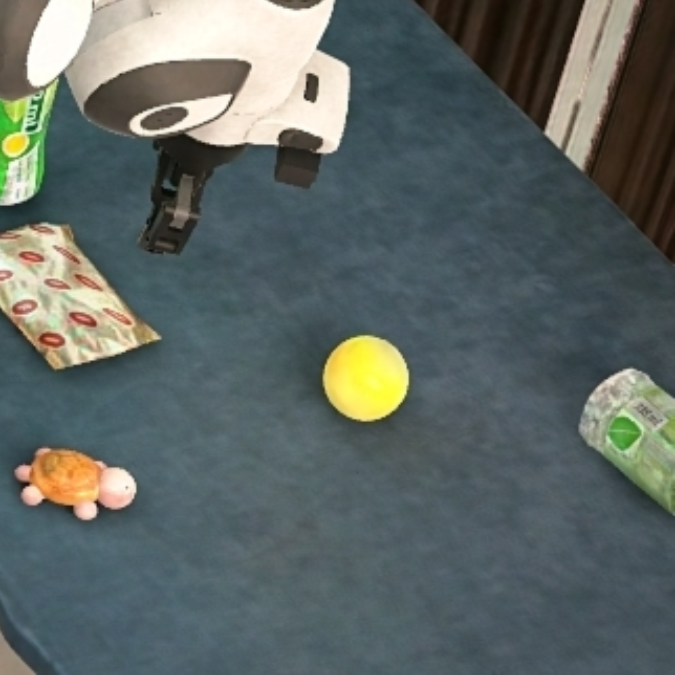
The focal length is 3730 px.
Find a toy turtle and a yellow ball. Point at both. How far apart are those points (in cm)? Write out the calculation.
Toy turtle: at (80, 470), depth ≈ 269.3 cm
Yellow ball: at (367, 388), depth ≈ 278.7 cm
Offset across the image ≈ 22.0 cm
Depth offset = 278.7 − 269.3 = 9.4 cm
Straight-line distance = √(offset across the image² + depth offset²) = √(22.0² + 9.4²) = 23.9 cm
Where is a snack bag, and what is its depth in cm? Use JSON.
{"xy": [51, 271], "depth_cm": 286.1}
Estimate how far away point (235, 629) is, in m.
2.633
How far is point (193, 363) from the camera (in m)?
2.846
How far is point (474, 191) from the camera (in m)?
3.072
